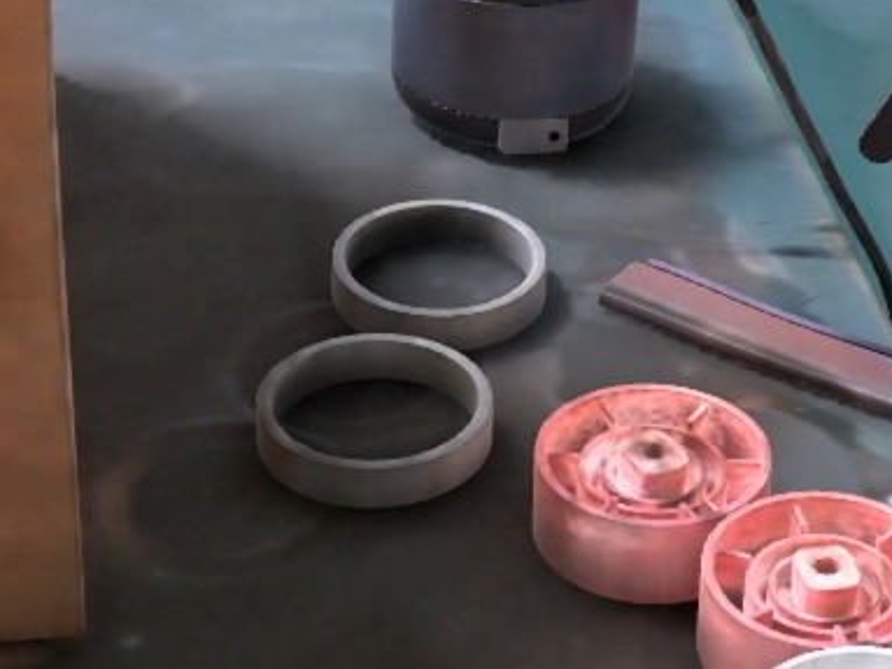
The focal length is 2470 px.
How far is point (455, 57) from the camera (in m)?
0.709
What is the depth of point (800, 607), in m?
0.541
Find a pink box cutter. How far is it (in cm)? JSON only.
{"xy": [706, 315], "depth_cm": 65.5}
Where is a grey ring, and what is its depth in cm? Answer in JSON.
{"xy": [434, 476], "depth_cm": 58.5}
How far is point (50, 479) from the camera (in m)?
0.510
